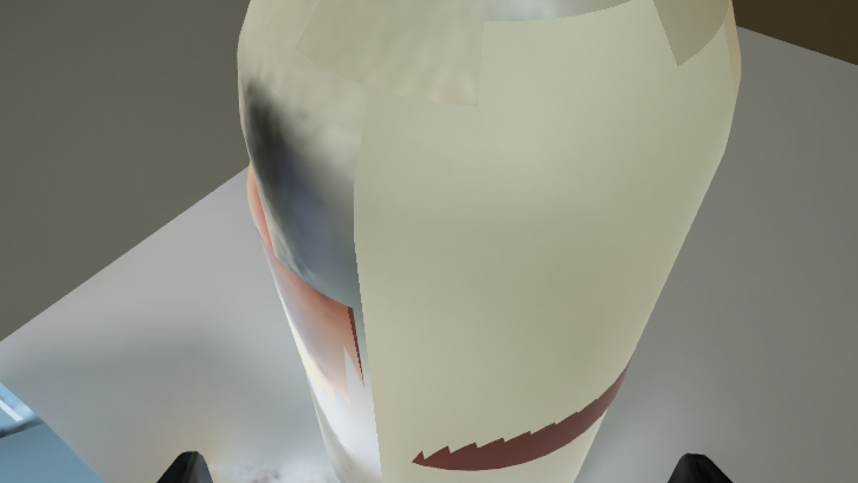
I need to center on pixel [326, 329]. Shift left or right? left
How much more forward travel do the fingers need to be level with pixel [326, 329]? 1 cm
